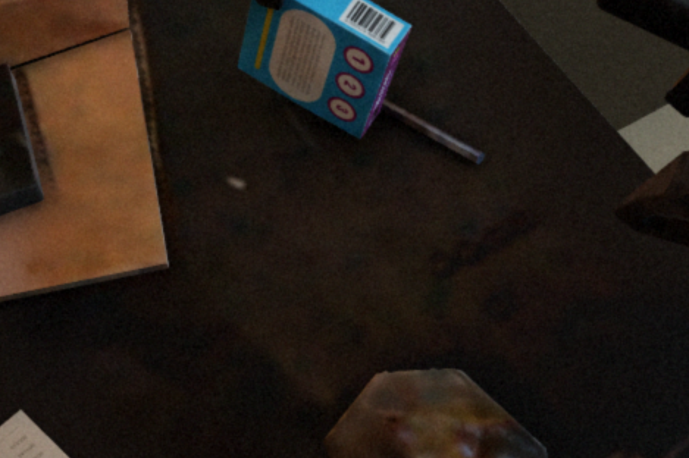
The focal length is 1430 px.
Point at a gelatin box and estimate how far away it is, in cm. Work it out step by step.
Pixel: (328, 77)
Opposite edges: (249, 4), (389, 83)
Size in the image = √((389 - 249)² + (83 - 4)²) = 161 px
Real size ≈ 9.2 cm
Depth = focal length × real size / size in the image = 1430 × 9.2 / 161 = 81.7 cm
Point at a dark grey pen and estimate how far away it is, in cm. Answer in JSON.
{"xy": [460, 148], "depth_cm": 85.4}
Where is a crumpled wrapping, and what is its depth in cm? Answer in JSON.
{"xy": [437, 445], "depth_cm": 70.0}
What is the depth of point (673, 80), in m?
1.446
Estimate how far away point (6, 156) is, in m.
0.869
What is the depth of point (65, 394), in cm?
80.1
